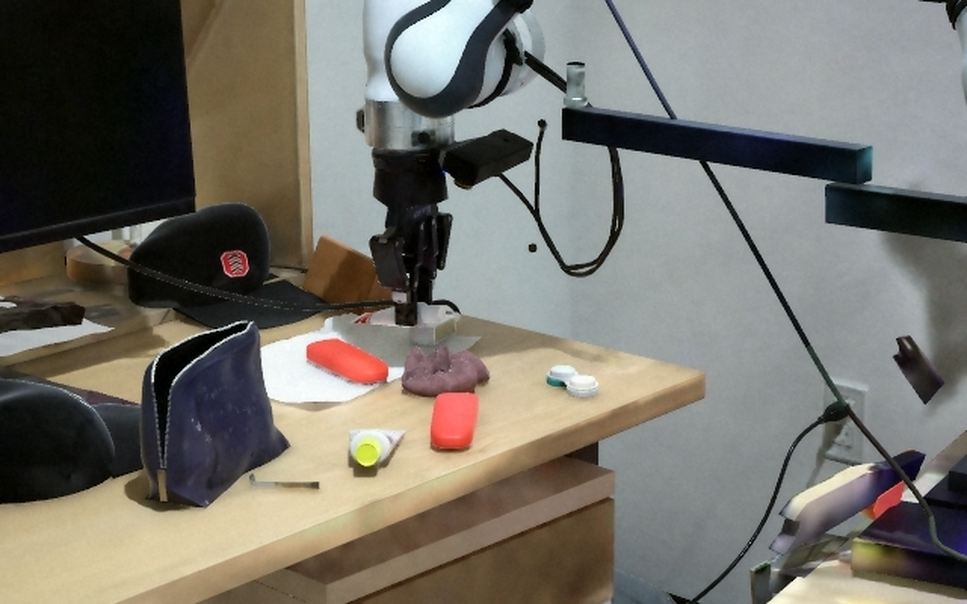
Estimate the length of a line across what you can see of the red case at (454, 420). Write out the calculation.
Physical span ≈ 4.1 cm
Edge pixels: (432, 420), (477, 420)
Span in the image = 477 − 432 = 45 px
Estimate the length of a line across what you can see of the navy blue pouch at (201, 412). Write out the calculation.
Physical span ≈ 13.4 cm
Edge pixels: (181, 340), (223, 492)
Span in the image = √((223 − 181)² + (492 − 340)²) = 158 px
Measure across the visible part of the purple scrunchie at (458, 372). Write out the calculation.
Physical span ≈ 8.4 cm
Edge pixels: (403, 372), (489, 372)
Span in the image = 489 − 403 = 86 px
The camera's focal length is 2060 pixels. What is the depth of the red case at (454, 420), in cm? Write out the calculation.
Distance from the camera = focal length × physical span / span in the image = 2060 × 4.1 / 45 = 187.7 cm
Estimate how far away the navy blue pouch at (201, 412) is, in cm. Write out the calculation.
Distance from the camera = focal length × physical span / span in the image = 2060 × 13.4 / 158 = 174.7 cm
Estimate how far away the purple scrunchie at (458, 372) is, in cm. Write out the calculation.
Distance from the camera = focal length × physical span / span in the image = 2060 × 8.4 / 86 = 201.2 cm
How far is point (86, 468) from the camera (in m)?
1.754
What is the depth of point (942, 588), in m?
1.610
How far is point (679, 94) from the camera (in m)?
2.961
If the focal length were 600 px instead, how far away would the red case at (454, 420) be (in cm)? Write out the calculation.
Distance from the camera = focal length × physical span / span in the image = 600 × 4.1 / 45 = 54.7 cm
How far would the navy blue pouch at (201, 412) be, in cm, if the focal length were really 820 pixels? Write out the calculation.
Distance from the camera = focal length × physical span / span in the image = 820 × 13.4 / 158 = 69.5 cm
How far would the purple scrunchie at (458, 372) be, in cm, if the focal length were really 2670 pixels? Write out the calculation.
Distance from the camera = focal length × physical span / span in the image = 2670 × 8.4 / 86 = 260.8 cm
